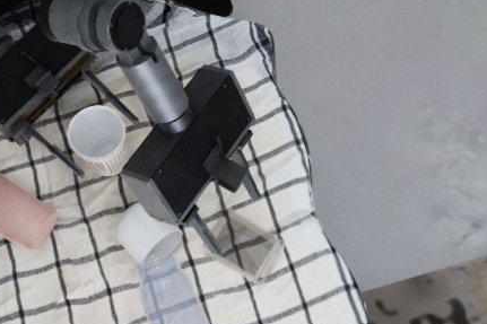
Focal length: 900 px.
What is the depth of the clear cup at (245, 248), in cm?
114.7
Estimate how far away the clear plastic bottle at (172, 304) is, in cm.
111.3
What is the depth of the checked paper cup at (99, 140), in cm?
110.5
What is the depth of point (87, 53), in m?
1.171
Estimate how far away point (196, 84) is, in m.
0.975
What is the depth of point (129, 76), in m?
0.878
